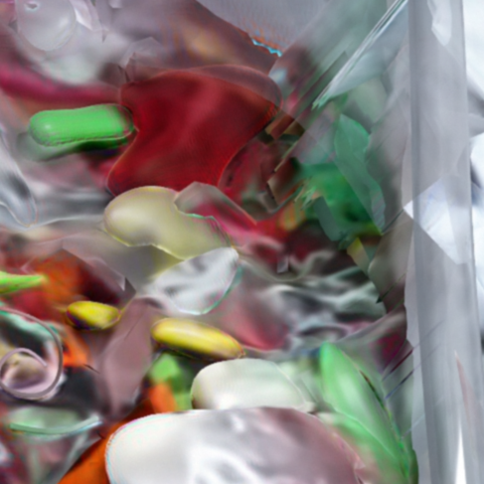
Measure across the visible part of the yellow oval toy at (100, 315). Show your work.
Physical size ≈ 2.1 cm
Edge pixels: (66, 315), (120, 315)
Size in pixels = 120 − 66 = 54 px
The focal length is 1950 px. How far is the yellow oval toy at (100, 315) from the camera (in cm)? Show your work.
Distance = focal length × physical size / size in pixels = 1950 × 2.1 / 54 = 75.8 cm
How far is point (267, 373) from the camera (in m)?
0.732
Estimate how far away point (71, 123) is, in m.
0.851
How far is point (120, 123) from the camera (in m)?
0.877
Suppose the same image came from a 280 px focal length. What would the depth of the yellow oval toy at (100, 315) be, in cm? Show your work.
Distance = focal length × physical size / size in pixels = 280 × 2.1 / 54 = 10.9 cm
